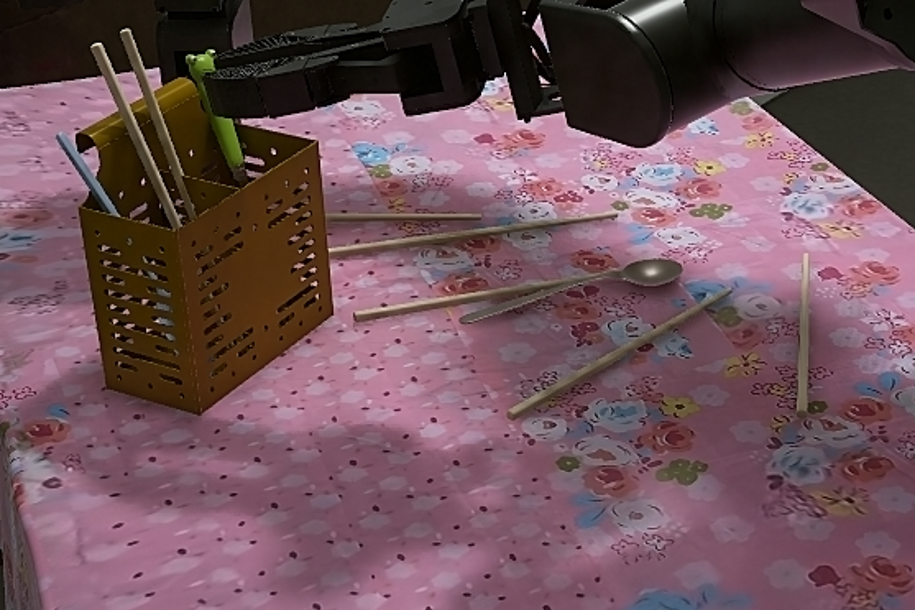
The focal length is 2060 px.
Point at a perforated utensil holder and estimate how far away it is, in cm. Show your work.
Pixel: (252, 277)
Edge pixels: (189, 80), (218, 400)
Apparent span = √((218 - 189)² + (400 - 80)²) = 321 px
Actual span ≈ 21.2 cm
Depth = focal length · actual span / apparent span = 2060 · 21.2 / 321 = 136.0 cm
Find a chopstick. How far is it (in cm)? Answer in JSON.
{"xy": [332, 219], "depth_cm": 154.5}
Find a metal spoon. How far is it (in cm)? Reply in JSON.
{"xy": [648, 267], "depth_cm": 147.2}
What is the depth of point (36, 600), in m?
1.180
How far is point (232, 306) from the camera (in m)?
1.313
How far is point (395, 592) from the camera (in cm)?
114.5
